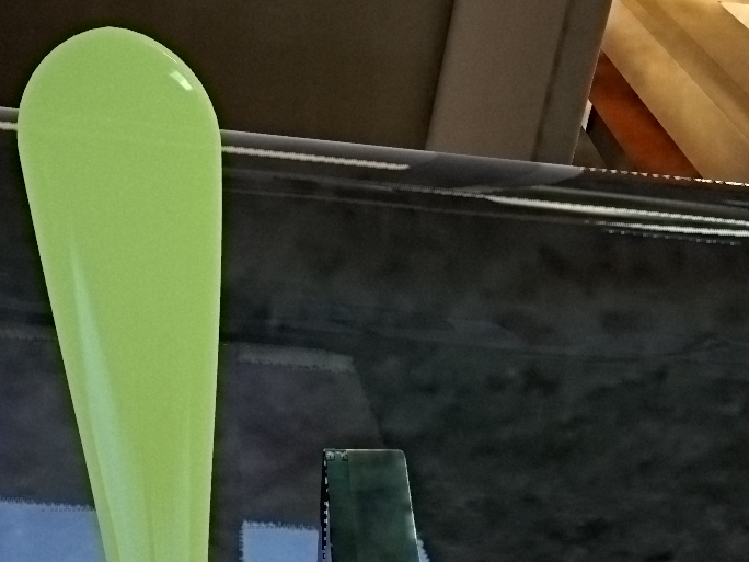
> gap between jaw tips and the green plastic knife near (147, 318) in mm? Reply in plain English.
Roughly 32mm.
